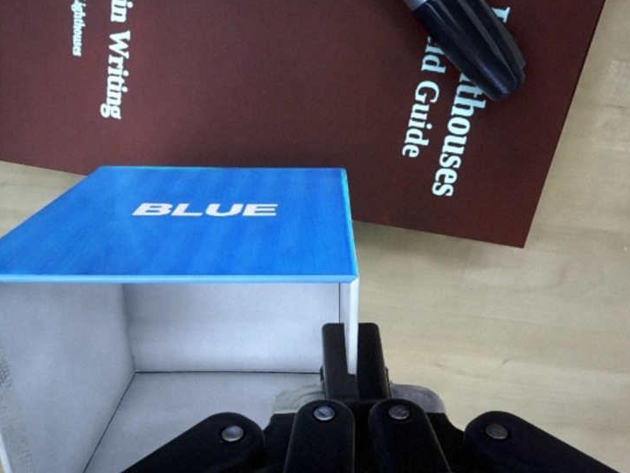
Range to the point at [172, 95]?
(a) 51.4 cm
(b) 24.1 cm
Answer: b
please estimate depth for the point at [102, 298]
(a) 20.6 cm
(b) 12.7 cm
(c) 33.4 cm
Answer: a
I want to know how far the point at [3, 396] is from the camera.
(a) 25.2 cm
(b) 14.3 cm
Answer: b
